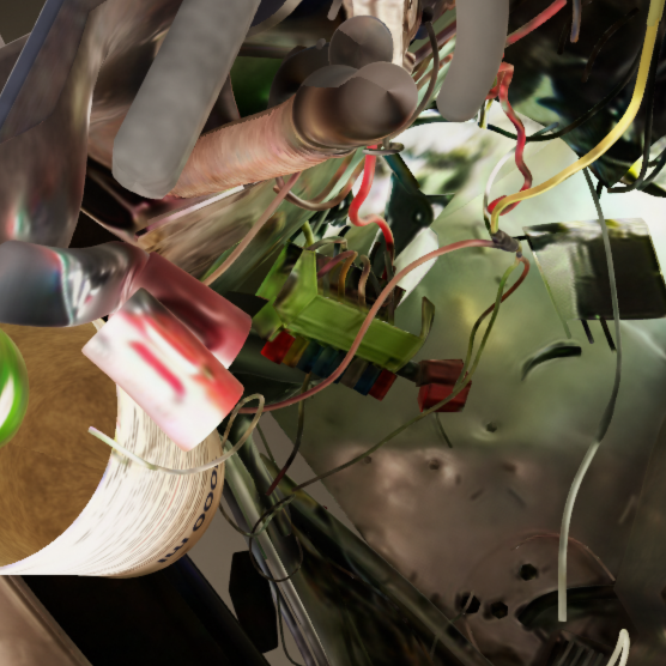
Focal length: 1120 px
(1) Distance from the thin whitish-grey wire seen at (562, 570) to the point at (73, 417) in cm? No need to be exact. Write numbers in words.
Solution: twenty-six centimetres
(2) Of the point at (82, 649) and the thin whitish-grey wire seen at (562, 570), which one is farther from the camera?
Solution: the point at (82, 649)
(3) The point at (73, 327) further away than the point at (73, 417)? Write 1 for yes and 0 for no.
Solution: 0
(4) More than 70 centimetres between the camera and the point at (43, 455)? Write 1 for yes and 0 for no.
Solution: 0
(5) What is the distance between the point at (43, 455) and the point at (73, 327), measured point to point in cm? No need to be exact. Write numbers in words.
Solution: ten centimetres
